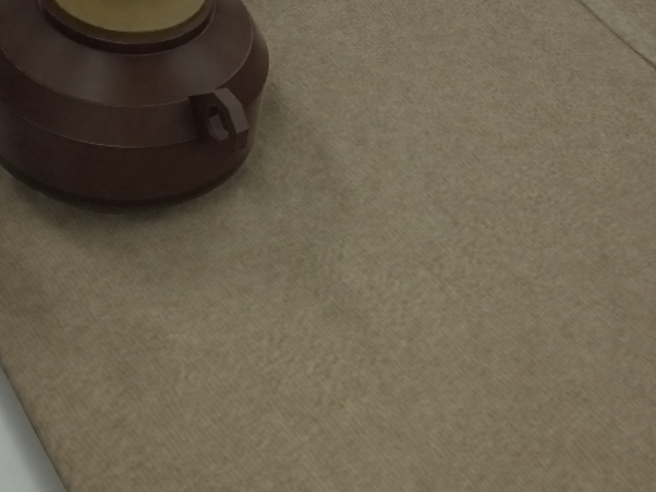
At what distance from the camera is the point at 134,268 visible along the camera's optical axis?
1.356 ft

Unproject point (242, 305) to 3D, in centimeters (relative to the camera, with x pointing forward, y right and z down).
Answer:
(40.9, -3.2, 2.3)

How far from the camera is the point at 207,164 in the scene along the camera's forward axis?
413 mm

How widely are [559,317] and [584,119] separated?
0.122m

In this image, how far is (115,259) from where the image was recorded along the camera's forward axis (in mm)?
415

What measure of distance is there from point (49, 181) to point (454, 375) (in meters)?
0.167

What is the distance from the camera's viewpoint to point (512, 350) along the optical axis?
0.415 metres

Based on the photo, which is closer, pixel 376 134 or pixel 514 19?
pixel 376 134

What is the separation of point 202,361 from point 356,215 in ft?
0.317

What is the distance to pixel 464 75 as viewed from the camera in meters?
0.516

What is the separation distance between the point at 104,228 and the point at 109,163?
1.58 inches

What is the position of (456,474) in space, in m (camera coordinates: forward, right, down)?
(0.380, 0.044, 0.078)

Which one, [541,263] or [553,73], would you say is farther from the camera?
[553,73]

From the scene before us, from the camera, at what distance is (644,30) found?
56.0cm

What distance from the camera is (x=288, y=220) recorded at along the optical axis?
1.451 feet

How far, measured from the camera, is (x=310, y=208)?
0.448m

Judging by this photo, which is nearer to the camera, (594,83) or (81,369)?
(81,369)
